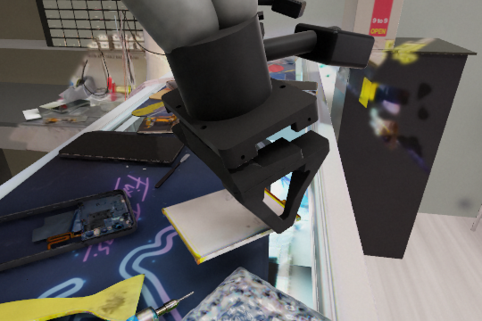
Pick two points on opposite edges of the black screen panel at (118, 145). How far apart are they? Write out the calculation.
Real size ≈ 16.1 cm
Edge pixels: (69, 142), (179, 150)
Size in pixels = √((179 - 69)² + (150 - 142)²) = 110 px
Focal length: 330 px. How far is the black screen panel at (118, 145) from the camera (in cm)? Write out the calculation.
Depth = focal length · real size / size in pixels = 330 · 16.1 / 110 = 48.3 cm
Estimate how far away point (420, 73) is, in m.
1.293
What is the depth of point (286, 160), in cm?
18.6
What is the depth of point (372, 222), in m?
1.646
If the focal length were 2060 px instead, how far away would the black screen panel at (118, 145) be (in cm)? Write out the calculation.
Depth = focal length · real size / size in pixels = 2060 · 16.1 / 110 = 301.5 cm
